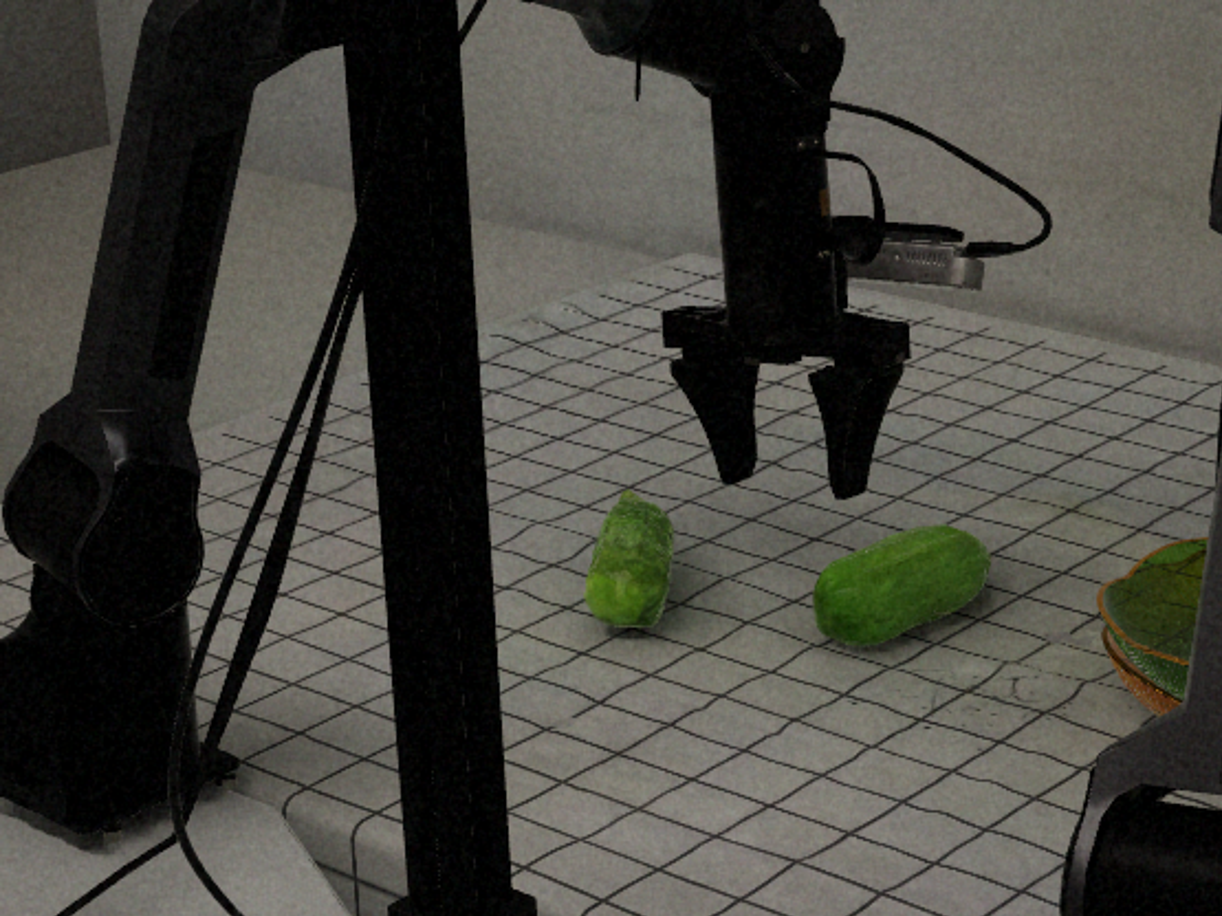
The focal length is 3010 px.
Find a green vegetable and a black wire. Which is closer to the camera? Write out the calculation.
Green vegetable: pixel (619, 560), depth ≈ 157.1 cm
Black wire: pixel (212, 619), depth ≈ 113.1 cm
Depths: 113.1 < 157.1
Closer: black wire
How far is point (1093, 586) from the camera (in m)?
1.631
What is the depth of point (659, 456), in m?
1.843
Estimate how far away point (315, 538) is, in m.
1.735
